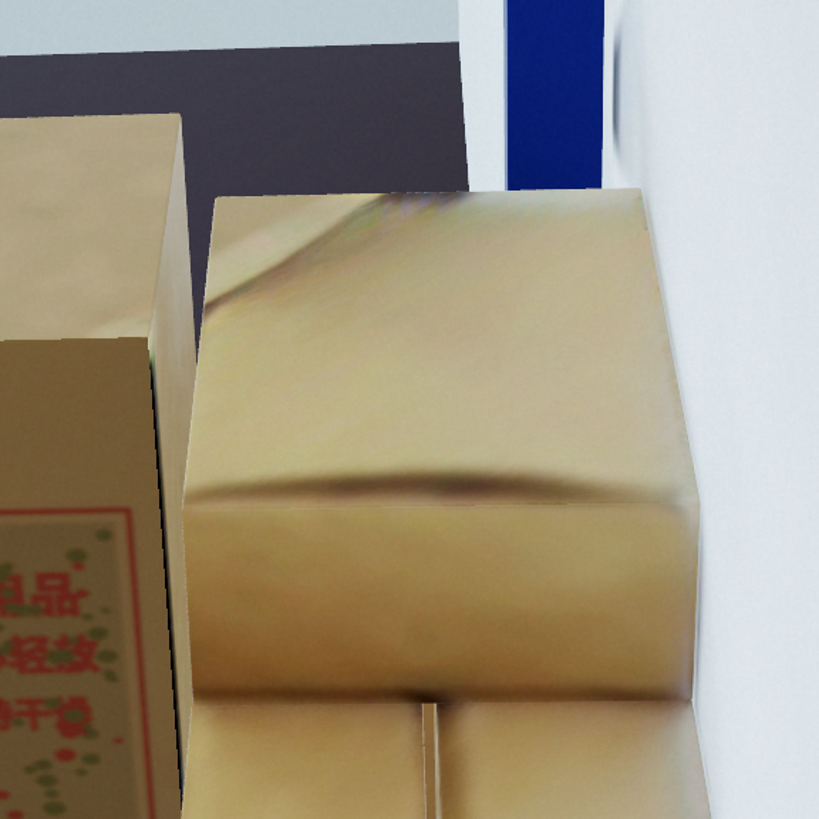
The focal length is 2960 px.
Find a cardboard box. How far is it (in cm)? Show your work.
Position in the image: (347, 367)
Opposite edges: (188, 450), (689, 443)
Size in the image = √((689 − 188)² + (450 − 443)²) = 501 px
Actual size ≈ 12.0 cm
Distance from the camera = focal length × actual size ÷ size in the image = 2960 × 12.0 ÷ 501 = 70.9 cm
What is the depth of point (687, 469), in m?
0.693
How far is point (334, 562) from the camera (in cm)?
69.3
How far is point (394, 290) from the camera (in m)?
0.781
